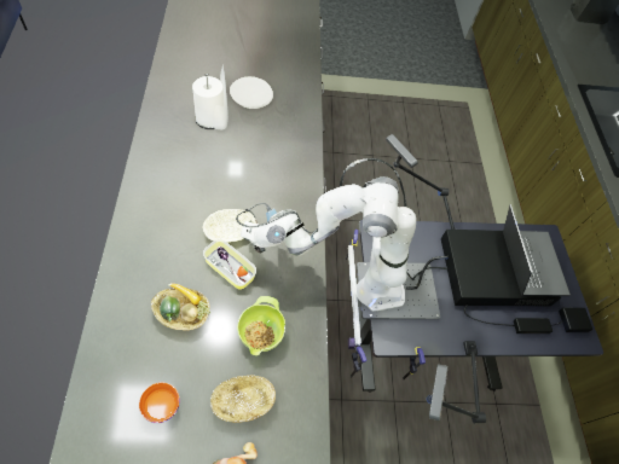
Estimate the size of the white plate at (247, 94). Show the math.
Actual span: about 22.9 cm
Edge pixels: (229, 91), (272, 91)
Span in pixels = 272 - 229 = 43 px
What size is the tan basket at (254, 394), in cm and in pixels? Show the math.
Actual span: about 23.5 cm
Edge pixels: (210, 399), (275, 399)
Span in pixels = 275 - 210 = 65 px
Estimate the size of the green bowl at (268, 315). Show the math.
Actual span: about 19.1 cm
Edge pixels: (252, 304), (270, 349)
Span in pixels = sqrt((270 - 252)^2 + (349 - 304)^2) = 48 px
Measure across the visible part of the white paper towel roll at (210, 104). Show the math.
Actual span: about 26.9 cm
Edge pixels: (208, 73), (212, 129)
Span in pixels = sqrt((212 - 208)^2 + (129 - 73)^2) = 56 px
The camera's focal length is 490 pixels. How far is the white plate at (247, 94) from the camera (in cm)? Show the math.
Depth = focal length * actual span / span in pixels = 490 * 22.9 / 43 = 261.0 cm
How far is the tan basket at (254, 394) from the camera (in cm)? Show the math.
Depth = focal length * actual span / span in pixels = 490 * 23.5 / 65 = 177.2 cm
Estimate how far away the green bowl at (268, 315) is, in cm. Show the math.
Depth = focal length * actual span / span in pixels = 490 * 19.1 / 48 = 195.0 cm
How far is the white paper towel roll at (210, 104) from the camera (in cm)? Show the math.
Depth = focal length * actual span / span in pixels = 490 * 26.9 / 56 = 235.4 cm
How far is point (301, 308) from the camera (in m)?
2.05
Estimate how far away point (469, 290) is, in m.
2.18
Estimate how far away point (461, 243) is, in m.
2.31
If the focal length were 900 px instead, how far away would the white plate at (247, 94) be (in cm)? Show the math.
Depth = focal length * actual span / span in pixels = 900 * 22.9 / 43 = 479.3 cm
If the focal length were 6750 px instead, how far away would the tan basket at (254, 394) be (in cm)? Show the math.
Depth = focal length * actual span / span in pixels = 6750 * 23.5 / 65 = 2440.4 cm
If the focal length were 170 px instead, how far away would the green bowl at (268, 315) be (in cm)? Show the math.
Depth = focal length * actual span / span in pixels = 170 * 19.1 / 48 = 67.6 cm
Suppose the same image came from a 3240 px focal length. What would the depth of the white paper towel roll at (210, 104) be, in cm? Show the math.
Depth = focal length * actual span / span in pixels = 3240 * 26.9 / 56 = 1556.4 cm
